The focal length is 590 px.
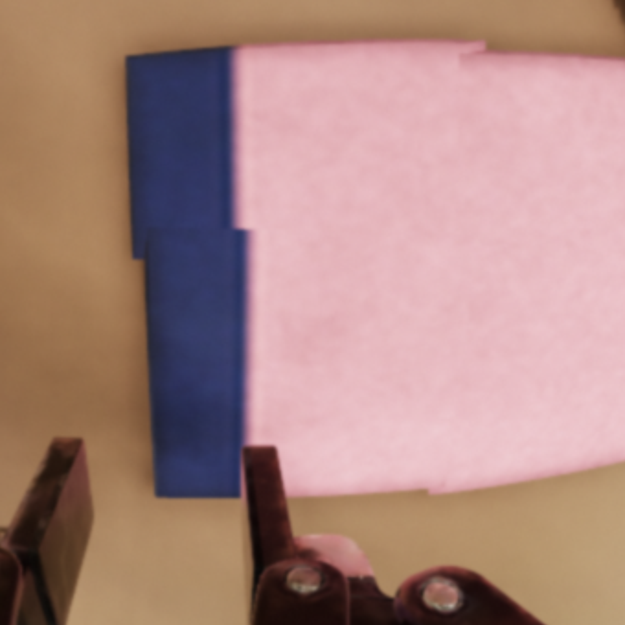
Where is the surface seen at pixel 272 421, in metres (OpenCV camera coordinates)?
(-0.009, 0.027, 0.143)

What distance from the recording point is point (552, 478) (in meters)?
0.171

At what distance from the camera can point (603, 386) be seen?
6.14 inches

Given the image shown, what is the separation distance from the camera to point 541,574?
18.5 centimetres

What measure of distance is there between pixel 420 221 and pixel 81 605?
0.495ft

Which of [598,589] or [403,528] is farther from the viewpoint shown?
[598,589]

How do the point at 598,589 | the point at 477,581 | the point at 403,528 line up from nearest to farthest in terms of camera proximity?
the point at 477,581
the point at 403,528
the point at 598,589

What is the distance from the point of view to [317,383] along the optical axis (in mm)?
142

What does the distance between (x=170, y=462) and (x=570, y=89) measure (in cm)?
13.7

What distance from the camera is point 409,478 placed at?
155 millimetres

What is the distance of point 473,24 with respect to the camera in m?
0.127

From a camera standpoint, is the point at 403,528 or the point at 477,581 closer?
the point at 477,581

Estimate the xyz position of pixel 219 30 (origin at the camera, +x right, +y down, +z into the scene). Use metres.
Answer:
(-0.019, -0.062, 0.119)

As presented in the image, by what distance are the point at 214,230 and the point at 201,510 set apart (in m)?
0.078

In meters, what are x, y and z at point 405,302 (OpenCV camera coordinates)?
(0.022, -0.002, 0.139)

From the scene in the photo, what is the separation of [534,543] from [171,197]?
157 millimetres

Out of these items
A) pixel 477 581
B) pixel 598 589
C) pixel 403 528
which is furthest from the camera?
pixel 598 589

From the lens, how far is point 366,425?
14.8 cm

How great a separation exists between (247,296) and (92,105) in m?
0.056

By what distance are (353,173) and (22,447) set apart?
11.0 centimetres

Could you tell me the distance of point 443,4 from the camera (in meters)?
0.124

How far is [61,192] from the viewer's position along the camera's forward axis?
12.3 centimetres
